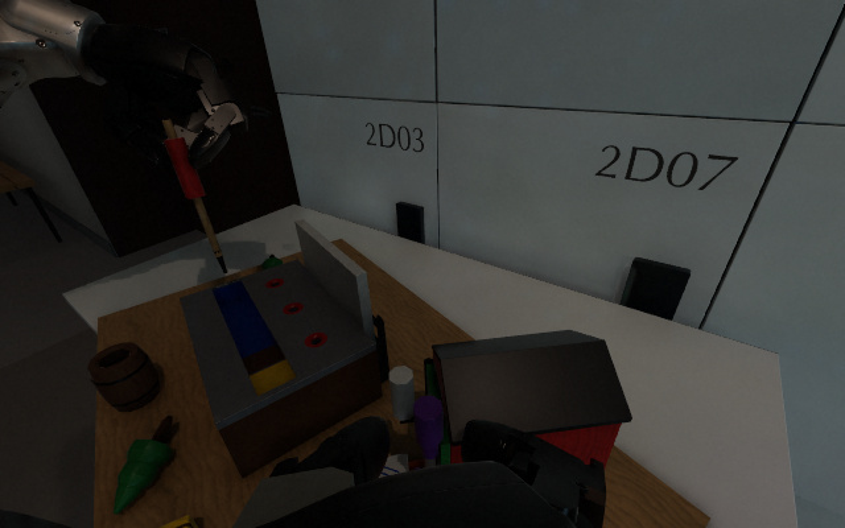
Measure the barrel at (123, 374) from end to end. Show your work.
Actual size ≈ 6.2 cm
Edges: (107, 347), (142, 406)
Apparent size = √((142 − 107)² + (406 − 347)²) = 69 px
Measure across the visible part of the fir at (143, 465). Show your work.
Actual size ≈ 2.8 cm
Edges: (126, 452), (156, 475)
Apparent size = √((156 − 126)² + (475 − 452)²) = 38 px
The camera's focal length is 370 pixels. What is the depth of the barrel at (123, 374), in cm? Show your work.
Distance from the camera = focal length × actual size ÷ apparent size = 370 × 6.2 ÷ 69 = 33.2 cm
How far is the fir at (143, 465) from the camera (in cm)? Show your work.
Distance from the camera = focal length × actual size ÷ apparent size = 370 × 2.8 ÷ 38 = 27.3 cm
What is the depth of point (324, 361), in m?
0.29
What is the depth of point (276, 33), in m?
0.65
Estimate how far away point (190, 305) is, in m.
0.36
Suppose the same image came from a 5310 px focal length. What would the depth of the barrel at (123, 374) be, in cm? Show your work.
Distance from the camera = focal length × actual size ÷ apparent size = 5310 × 6.2 ÷ 69 = 477.1 cm
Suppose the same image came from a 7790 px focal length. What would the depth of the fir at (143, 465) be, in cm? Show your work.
Distance from the camera = focal length × actual size ÷ apparent size = 7790 × 2.8 ÷ 38 = 574.0 cm
